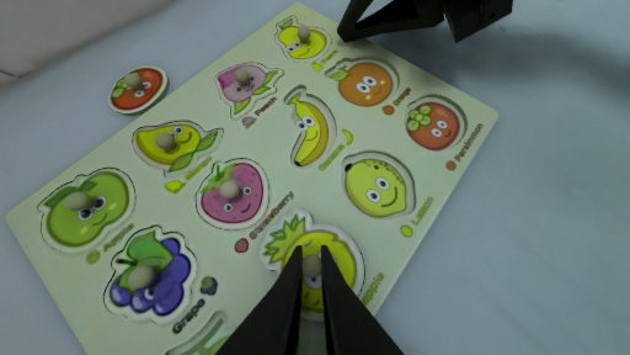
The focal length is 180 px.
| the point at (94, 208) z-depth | 4.9 in |
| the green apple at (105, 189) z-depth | 5.1 in |
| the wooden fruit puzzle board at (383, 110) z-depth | 5.9 in |
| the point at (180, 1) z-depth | 8.2 in |
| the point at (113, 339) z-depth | 4.0 in |
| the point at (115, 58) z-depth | 7.1 in |
